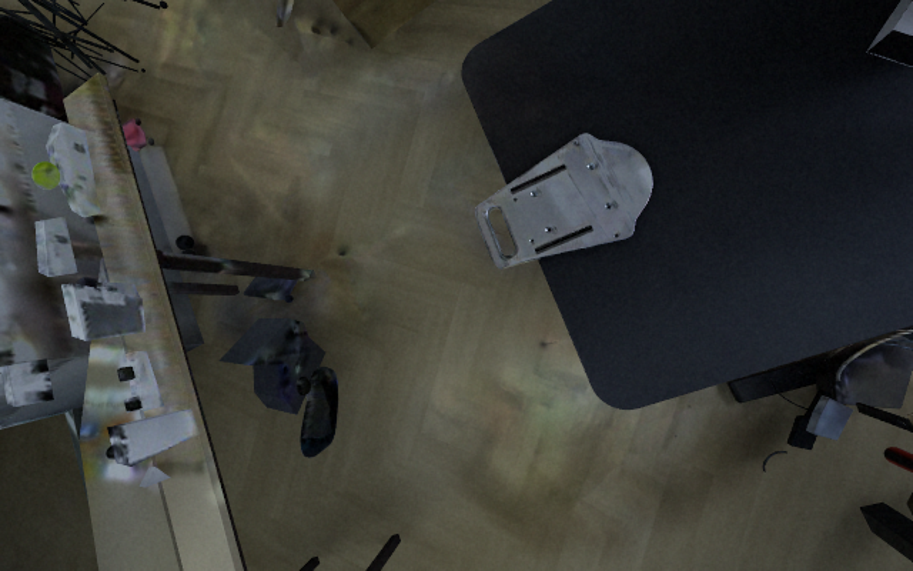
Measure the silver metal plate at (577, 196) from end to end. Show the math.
Actual size: about 28.3 cm
Endpoints: (476, 216), (651, 175)
Apparent size = sqrt((651 - 476)^2 + (216 - 175)^2) = 180 px
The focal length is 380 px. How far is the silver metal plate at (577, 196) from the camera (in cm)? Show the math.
Distance = focal length * actual size / apparent size = 380 * 28.3 / 180 = 59.7 cm
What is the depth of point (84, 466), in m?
0.99
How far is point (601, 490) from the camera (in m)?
1.28
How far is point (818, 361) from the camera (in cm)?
110.9
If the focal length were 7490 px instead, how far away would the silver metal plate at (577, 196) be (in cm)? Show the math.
Distance = focal length * actual size / apparent size = 7490 * 28.3 / 180 = 1177.6 cm
